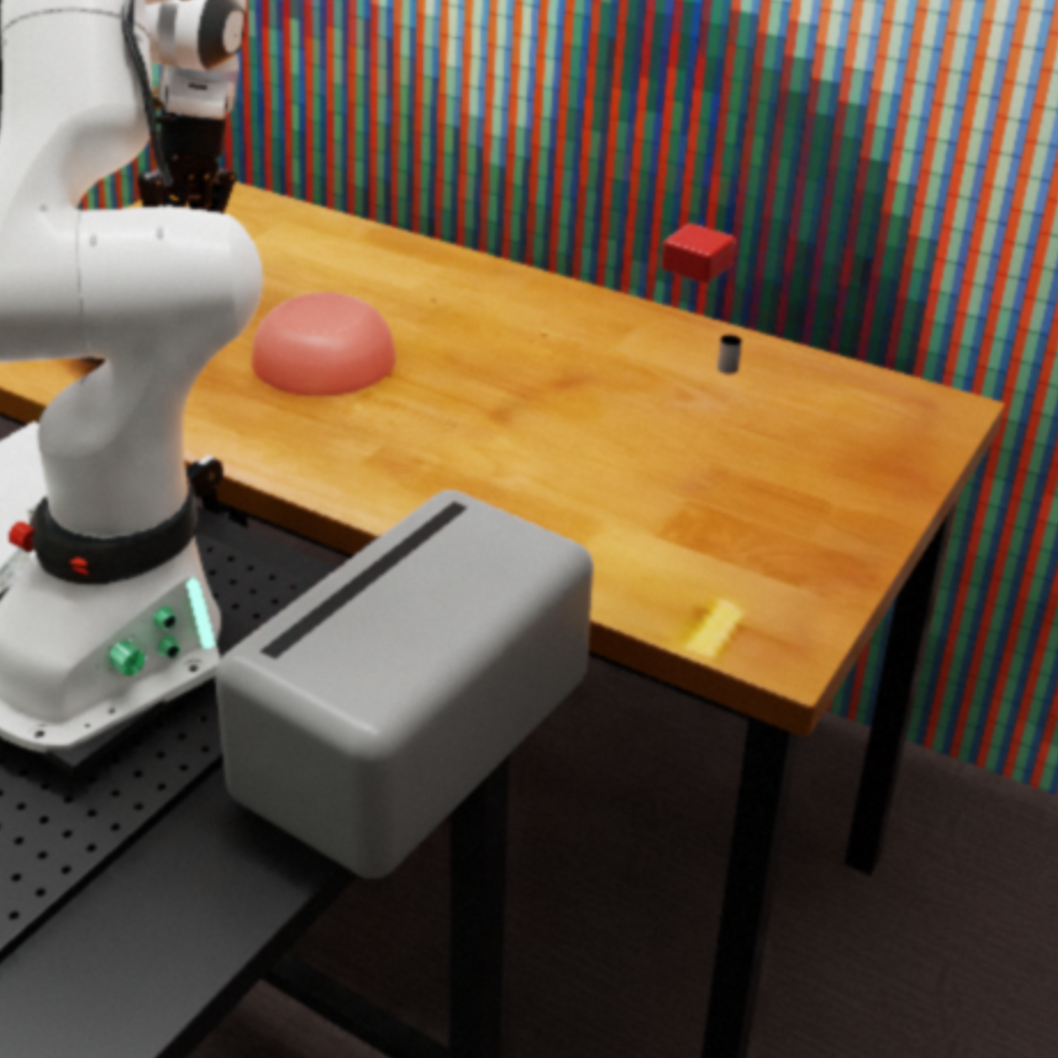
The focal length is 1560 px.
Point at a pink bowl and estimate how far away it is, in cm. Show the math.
Pixel: (343, 336)
Opposite edges: (253, 343), (392, 343)
Size in the image = 392 - 253 = 139 px
Actual size ≈ 15.9 cm
Distance = focal length × actual size / size in the image = 1560 × 15.9 / 139 = 178.4 cm
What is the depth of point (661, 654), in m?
1.415
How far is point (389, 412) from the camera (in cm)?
173.8
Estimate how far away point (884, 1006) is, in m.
1.962
